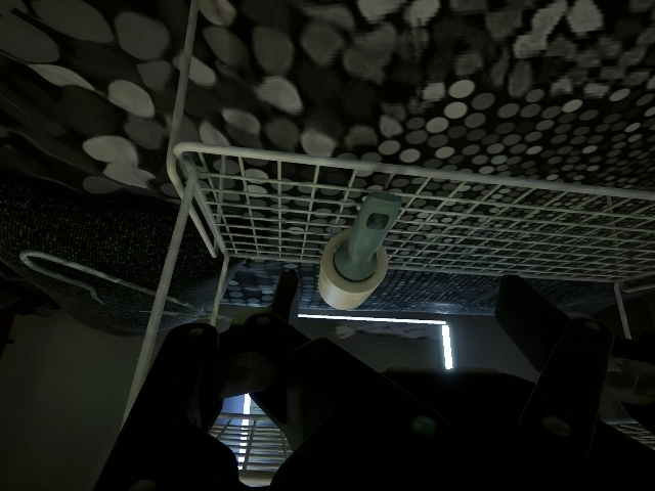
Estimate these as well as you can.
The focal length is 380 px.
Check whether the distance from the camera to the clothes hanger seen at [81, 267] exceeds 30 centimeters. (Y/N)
Y.
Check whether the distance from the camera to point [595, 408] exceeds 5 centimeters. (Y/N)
Y.
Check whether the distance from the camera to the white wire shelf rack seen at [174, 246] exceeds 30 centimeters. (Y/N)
N.
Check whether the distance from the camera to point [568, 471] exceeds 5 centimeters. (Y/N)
Y.
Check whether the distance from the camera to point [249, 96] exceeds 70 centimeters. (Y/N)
N.
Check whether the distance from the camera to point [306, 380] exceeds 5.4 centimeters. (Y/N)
Y.
